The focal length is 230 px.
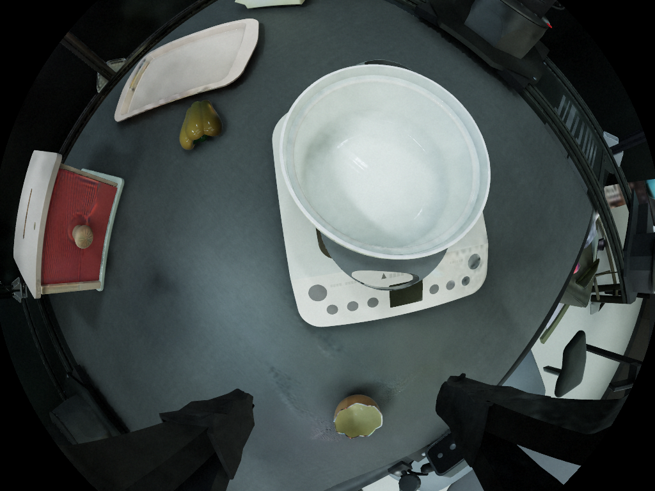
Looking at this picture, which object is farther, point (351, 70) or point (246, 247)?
point (246, 247)

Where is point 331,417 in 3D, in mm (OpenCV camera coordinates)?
(4, 172, 187)

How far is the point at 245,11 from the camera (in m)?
0.21

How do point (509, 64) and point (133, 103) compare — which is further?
point (133, 103)

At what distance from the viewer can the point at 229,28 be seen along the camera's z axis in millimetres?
205

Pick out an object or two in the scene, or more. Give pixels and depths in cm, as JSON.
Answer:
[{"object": "rectangular board", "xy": [190, 62], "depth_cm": 20.8}, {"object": "white pot", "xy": [389, 123], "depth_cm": 15.5}, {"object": "eggshell cup", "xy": [355, 417], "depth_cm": 17.9}, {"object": "wooden box", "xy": [71, 220], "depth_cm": 13.6}]

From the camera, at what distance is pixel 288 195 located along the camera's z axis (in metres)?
0.16

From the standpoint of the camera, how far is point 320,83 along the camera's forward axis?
10.7 centimetres

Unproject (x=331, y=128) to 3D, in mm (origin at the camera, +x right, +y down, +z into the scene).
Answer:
(3, -85, 154)

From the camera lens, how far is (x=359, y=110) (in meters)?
0.15

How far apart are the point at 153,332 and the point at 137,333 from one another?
0.098 ft

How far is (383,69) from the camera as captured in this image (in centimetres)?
10.8

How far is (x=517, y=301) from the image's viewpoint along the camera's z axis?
7.36 inches

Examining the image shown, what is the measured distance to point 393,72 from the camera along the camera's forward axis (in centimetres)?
10.9

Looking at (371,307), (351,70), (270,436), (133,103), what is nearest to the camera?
(351,70)

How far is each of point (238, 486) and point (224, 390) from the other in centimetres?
19.3

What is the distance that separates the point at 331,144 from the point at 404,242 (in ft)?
0.28

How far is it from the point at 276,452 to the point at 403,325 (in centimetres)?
20.8
